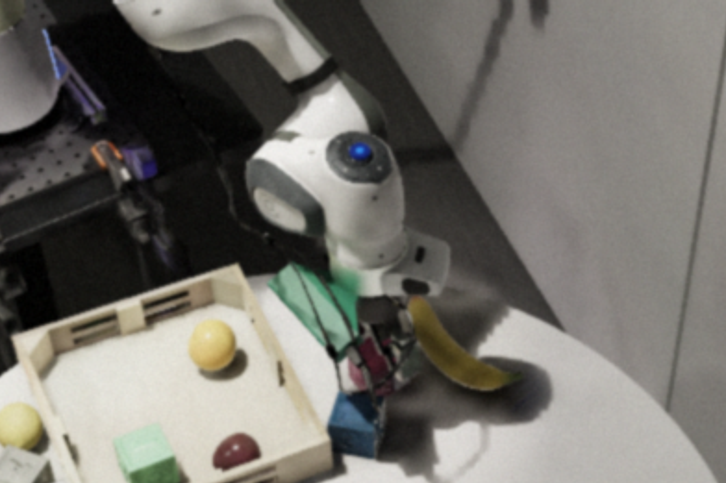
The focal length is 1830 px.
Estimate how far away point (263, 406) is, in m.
2.15
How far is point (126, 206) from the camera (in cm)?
233.5
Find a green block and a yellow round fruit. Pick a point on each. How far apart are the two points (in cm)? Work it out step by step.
Green block: pixel (139, 450), depth ≈ 204.1 cm
Yellow round fruit: pixel (202, 352), depth ≈ 214.0 cm
Gap across the image ≈ 12.1 cm
Depth gap = 214.0 − 204.1 = 9.9 cm
Straight-line distance = √(gap across the image² + depth gap²) = √(12.1² + 9.9²) = 15.6 cm
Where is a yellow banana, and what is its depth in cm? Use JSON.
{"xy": [441, 348], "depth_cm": 217.8}
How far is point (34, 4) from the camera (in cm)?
254.7
